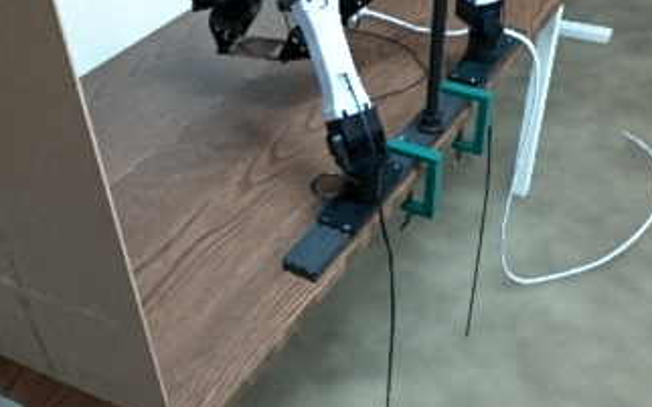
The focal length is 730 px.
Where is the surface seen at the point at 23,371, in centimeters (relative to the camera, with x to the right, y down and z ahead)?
(-42.6, 23.7, 99.4)

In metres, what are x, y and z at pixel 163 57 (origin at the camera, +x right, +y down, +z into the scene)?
(-0.389, -0.347, 1.712)

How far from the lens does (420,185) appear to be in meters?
2.518

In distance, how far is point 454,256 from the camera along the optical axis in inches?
88.36

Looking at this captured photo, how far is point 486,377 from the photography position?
6.221 feet

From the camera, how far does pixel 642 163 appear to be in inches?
101.68

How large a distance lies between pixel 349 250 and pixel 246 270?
168 mm

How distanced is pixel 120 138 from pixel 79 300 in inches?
26.86

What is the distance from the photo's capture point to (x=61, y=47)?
58.6 centimetres

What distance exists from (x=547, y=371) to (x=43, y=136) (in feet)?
5.140

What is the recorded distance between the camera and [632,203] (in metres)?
2.418

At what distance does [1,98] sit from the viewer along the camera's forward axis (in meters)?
0.660

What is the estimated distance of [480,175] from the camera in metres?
2.553

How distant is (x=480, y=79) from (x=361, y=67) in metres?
0.273

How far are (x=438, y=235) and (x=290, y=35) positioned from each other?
1113 millimetres

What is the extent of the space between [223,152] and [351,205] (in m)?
0.315

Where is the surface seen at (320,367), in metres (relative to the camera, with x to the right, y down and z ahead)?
(-0.017, 0.430, 1.924)

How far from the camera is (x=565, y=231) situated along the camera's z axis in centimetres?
232.0
